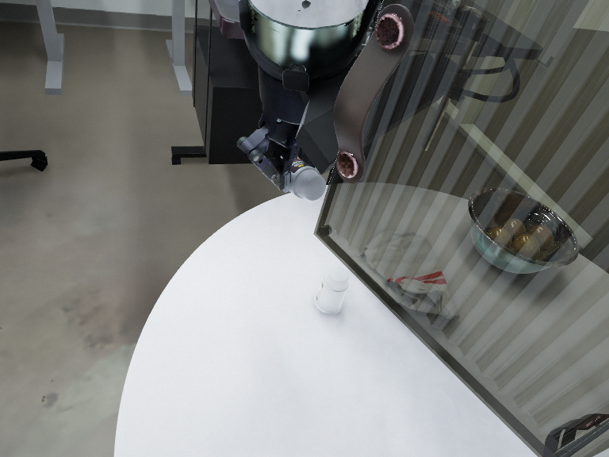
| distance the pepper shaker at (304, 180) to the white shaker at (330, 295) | 0.21m. |
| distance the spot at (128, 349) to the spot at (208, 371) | 0.89m. |
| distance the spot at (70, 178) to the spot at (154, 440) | 1.58m. |
